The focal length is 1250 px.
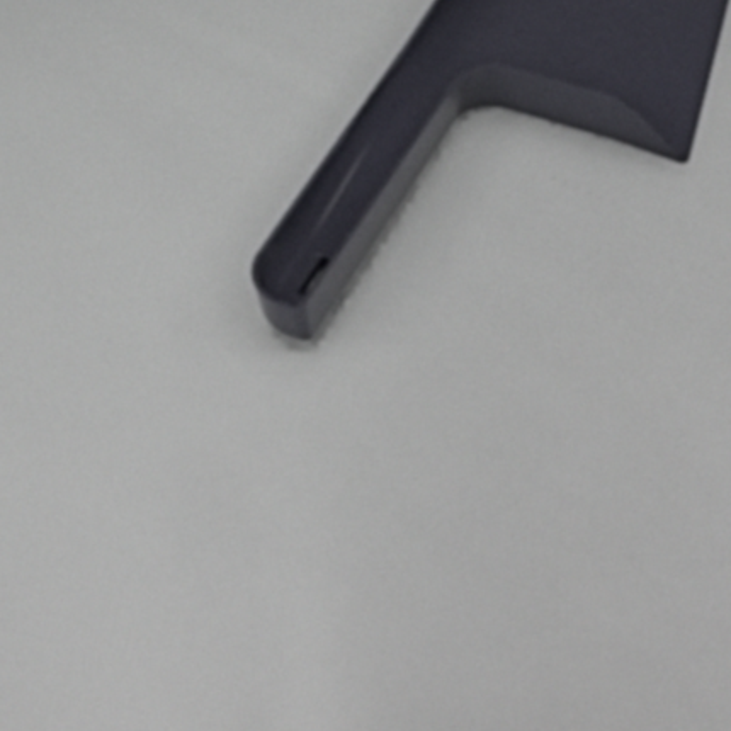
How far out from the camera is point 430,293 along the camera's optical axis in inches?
18.71

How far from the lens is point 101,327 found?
47.4 cm

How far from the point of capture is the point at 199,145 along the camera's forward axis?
52.5 centimetres

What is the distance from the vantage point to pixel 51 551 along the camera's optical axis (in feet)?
1.380

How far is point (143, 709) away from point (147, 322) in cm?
15.3

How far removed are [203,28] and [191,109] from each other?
0.049 metres

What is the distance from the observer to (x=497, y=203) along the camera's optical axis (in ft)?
1.635

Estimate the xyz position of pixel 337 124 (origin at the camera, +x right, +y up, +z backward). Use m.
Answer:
(-0.012, 0.097, -0.527)

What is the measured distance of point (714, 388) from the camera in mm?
445

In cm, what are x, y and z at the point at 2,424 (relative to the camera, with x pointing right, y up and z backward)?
(-13.2, -2.2, -45.2)

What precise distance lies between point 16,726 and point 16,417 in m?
0.118

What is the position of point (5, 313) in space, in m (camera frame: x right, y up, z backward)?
(-0.138, 0.019, -0.481)

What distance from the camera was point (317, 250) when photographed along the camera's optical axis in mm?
475

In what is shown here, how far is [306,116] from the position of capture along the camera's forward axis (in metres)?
0.531

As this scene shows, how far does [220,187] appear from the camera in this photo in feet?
1.676
